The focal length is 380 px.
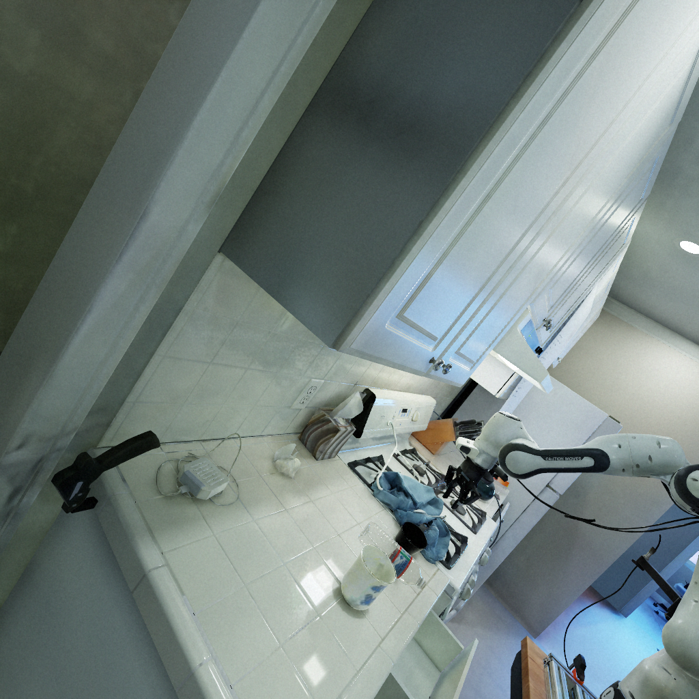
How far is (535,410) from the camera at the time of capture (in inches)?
95.33

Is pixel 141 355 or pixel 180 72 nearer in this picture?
pixel 180 72

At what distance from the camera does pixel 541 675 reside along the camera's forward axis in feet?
3.502

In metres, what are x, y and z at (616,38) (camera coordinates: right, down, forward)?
(0.351, -0.409, 0.505)

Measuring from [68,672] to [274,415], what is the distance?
64.4 centimetres

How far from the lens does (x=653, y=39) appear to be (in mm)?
585

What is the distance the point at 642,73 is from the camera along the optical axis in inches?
24.97

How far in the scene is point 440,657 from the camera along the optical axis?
3.423ft

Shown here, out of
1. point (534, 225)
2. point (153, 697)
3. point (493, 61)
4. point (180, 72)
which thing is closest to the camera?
point (493, 61)

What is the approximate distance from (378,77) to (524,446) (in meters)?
0.925

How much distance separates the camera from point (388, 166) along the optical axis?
51.7 centimetres

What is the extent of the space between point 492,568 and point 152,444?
243.3 centimetres

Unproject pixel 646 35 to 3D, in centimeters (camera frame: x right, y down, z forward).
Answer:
(43.4, -45.9, 56.0)

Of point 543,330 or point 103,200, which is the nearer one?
point 103,200

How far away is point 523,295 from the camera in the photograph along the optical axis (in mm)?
994

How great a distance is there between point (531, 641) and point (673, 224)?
1782 mm

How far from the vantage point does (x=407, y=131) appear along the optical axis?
1.676 ft
